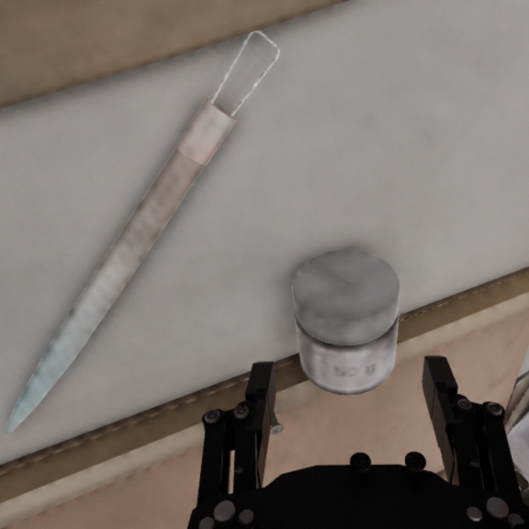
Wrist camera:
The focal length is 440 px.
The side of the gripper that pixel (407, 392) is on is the right.
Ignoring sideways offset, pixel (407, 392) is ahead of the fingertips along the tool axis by 4 inches.
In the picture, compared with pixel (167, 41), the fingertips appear lower.
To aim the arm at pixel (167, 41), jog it 2 inches left and 5 inches up.
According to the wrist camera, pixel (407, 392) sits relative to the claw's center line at 5 inches down.
